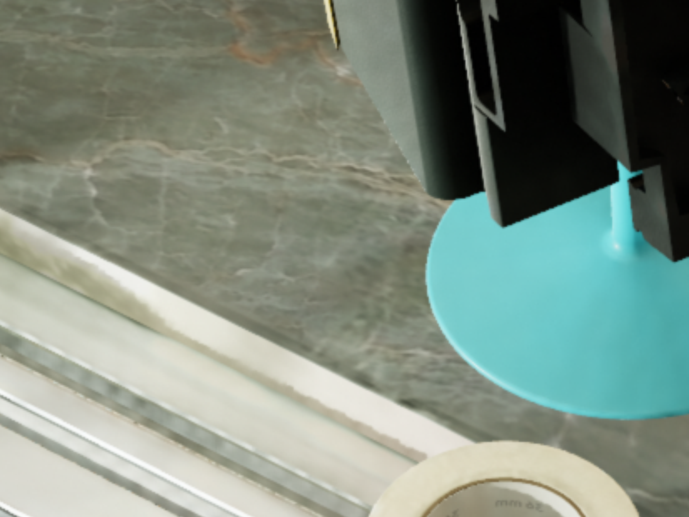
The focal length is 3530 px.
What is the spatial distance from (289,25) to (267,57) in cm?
1.4

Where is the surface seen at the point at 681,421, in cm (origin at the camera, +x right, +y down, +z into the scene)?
(8.5, 4.1, 89.2)

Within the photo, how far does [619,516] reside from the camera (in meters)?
0.825

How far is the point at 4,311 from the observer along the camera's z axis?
960 mm

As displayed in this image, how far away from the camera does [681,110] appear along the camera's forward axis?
49.1cm

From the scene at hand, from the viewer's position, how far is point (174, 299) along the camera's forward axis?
93.7 centimetres

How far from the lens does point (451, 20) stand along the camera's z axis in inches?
20.00

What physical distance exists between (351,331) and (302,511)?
6.1 centimetres

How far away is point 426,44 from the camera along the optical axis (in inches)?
20.04

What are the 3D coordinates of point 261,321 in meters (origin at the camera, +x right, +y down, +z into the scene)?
(-0.022, 0.016, 0.926)

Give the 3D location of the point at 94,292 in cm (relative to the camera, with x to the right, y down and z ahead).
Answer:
(-6.8, 0.9, 95.9)

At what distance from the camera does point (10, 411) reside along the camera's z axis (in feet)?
3.024

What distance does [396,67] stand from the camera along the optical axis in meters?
0.519

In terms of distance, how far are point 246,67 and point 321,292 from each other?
0.093 metres

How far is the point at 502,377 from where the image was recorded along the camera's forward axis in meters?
0.624
